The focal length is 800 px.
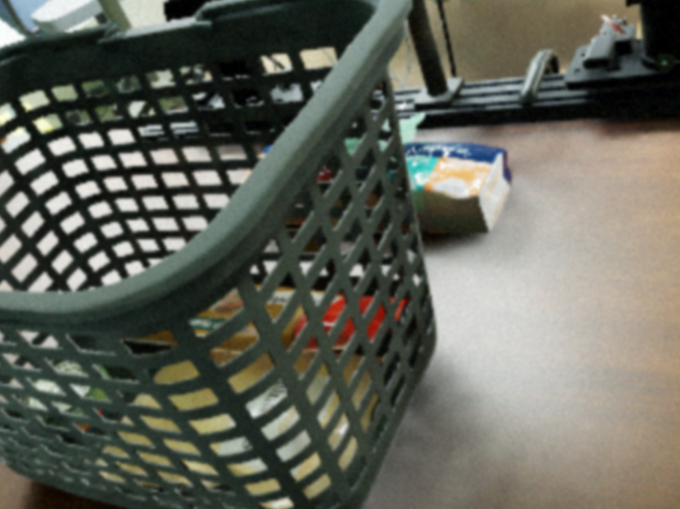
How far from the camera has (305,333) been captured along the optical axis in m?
0.416

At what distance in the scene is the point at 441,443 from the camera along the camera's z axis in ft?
1.827

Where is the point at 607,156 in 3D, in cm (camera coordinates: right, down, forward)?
(24.5, -8.9, 74.7)

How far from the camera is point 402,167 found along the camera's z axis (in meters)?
0.507

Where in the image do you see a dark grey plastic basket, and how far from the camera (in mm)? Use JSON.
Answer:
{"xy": [225, 253], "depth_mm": 323}

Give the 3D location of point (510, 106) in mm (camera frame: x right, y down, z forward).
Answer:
(174, -150, 833)

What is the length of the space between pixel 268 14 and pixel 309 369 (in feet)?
0.821

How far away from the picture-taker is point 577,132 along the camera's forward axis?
793mm

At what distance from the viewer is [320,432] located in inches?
17.52

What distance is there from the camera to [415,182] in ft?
2.378

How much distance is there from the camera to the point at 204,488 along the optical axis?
47.0 centimetres

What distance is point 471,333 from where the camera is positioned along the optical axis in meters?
0.630
